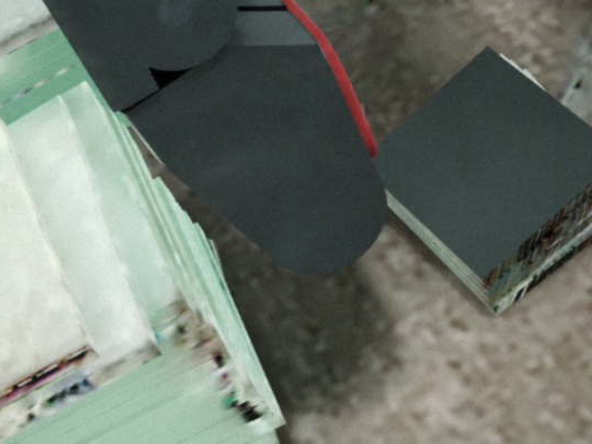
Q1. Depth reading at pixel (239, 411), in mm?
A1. 269

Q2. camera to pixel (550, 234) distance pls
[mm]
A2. 286

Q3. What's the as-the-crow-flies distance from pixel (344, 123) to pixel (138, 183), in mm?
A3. 64

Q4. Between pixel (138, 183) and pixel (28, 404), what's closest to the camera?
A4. pixel (28, 404)

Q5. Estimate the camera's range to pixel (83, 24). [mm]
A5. 190

